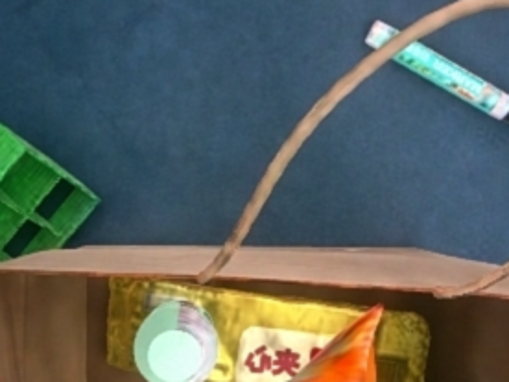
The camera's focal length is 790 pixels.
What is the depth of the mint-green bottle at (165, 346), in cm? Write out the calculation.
Physical size ≈ 3.5 cm
Edge pixels: (135, 346), (217, 346)
Size in pixels = 217 − 135 = 82 px
Distance = focal length × physical size ÷ size in pixels = 790 × 3.5 ÷ 82 = 33.7 cm
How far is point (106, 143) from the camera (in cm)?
47.2
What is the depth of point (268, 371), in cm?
44.7
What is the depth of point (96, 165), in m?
0.472
